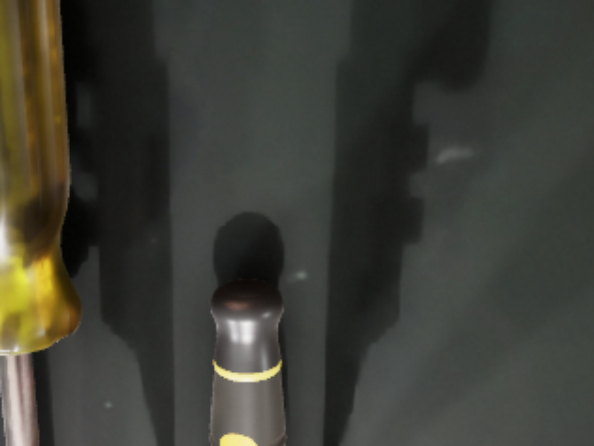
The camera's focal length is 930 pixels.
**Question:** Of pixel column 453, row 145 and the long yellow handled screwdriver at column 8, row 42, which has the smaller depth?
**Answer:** It's the long yellow handled screwdriver at column 8, row 42.

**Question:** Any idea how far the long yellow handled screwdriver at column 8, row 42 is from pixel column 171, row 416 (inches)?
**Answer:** Around 3.1 in, point to point.

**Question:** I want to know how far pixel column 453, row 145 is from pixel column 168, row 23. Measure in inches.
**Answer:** roughly 2.1 in

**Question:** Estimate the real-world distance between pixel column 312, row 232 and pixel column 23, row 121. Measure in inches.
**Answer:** Looks like 2.2 in.

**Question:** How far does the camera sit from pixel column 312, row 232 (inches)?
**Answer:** It's about 6.5 in away.

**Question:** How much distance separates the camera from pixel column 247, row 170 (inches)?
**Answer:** 6.4 in or so.

